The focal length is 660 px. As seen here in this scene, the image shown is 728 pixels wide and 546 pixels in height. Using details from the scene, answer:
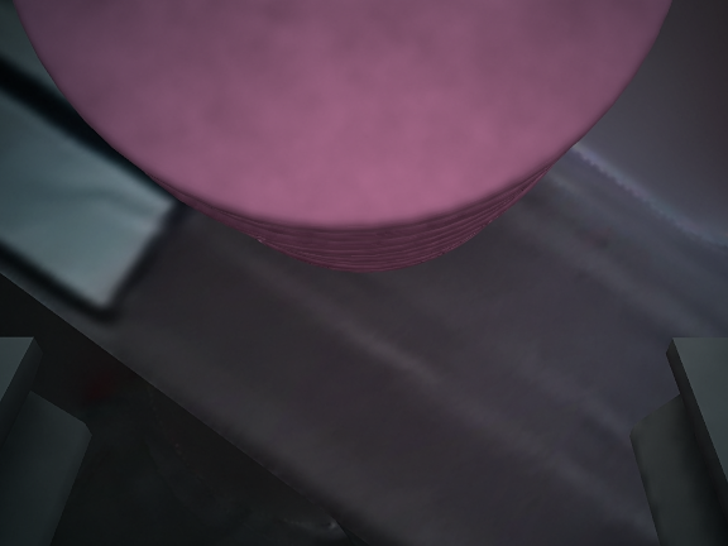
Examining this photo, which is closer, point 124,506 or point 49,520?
point 49,520

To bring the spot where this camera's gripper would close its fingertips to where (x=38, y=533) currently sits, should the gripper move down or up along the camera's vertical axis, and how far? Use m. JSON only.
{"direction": "down", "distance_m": 0.024}

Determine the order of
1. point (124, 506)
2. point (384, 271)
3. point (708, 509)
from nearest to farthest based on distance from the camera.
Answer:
point (708, 509) < point (384, 271) < point (124, 506)

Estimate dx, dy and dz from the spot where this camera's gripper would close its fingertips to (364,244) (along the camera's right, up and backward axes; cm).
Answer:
(0.1, 1.1, -0.3)

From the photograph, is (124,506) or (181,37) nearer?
(181,37)

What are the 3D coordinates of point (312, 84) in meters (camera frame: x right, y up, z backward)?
(-0.006, 0.023, -0.082)

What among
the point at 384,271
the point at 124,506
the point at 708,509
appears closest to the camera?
the point at 708,509

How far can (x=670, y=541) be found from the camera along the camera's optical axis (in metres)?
0.076

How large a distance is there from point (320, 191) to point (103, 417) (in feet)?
2.498

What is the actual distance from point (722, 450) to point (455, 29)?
0.056 m

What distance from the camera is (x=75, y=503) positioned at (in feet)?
2.497

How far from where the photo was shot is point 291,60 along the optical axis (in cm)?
8.2

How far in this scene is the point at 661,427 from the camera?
84 millimetres

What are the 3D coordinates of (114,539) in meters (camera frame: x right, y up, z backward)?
(-0.277, -0.297, -0.757)

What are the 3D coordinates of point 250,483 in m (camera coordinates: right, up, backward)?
(-0.126, -0.236, -0.751)

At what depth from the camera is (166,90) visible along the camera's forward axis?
0.272 feet

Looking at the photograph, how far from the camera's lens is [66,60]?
8.4cm

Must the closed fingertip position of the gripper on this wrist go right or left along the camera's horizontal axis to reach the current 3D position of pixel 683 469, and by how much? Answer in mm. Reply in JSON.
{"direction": "right", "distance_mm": 39}

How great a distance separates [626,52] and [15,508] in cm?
9.1

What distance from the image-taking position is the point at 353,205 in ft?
0.265

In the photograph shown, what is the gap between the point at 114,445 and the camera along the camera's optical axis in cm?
76.2

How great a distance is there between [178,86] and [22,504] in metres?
0.053

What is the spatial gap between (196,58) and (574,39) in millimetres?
47

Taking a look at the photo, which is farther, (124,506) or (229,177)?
(124,506)

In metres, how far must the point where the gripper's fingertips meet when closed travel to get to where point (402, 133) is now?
0.028

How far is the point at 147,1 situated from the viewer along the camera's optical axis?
0.084 m
